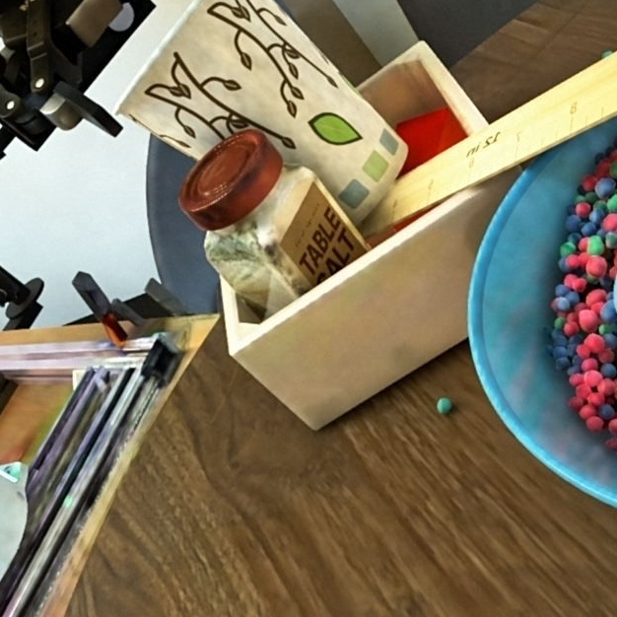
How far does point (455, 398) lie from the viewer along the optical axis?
0.328 metres

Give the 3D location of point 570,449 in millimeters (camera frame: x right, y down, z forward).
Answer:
(69, 37, 221)

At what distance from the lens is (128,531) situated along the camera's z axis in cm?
39.7

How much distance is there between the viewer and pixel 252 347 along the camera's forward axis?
0.327 m

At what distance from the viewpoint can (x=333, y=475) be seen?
0.341 meters

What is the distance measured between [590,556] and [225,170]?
187 millimetres

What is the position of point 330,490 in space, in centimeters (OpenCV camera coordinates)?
(0.9, 7.3, 33.7)

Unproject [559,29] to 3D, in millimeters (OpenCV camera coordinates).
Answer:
(136, -152, 443)

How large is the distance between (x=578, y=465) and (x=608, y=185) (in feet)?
0.350

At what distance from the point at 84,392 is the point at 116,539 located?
0.507 meters

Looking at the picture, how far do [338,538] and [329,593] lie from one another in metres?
0.021

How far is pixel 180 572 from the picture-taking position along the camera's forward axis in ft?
1.178

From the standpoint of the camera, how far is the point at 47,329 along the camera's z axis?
113.5 cm

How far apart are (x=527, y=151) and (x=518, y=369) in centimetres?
7.4

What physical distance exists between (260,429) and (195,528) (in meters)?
0.052

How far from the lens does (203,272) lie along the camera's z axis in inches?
66.17

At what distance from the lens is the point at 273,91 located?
1.096 feet

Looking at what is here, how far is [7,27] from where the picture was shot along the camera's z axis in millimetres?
448
